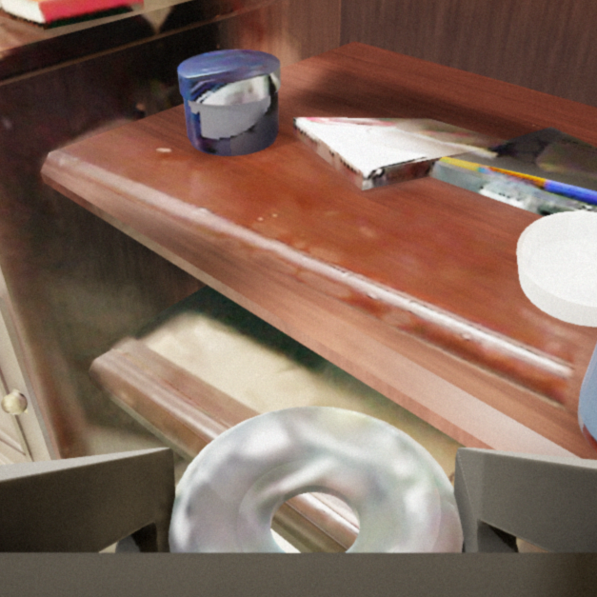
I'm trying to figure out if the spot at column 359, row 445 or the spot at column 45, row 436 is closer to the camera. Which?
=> the spot at column 359, row 445
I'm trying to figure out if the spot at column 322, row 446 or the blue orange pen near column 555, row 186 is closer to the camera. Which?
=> the spot at column 322, row 446
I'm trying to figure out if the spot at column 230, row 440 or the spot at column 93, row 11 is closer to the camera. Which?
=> the spot at column 230, row 440
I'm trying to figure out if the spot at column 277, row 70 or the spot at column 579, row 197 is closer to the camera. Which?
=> the spot at column 579, row 197
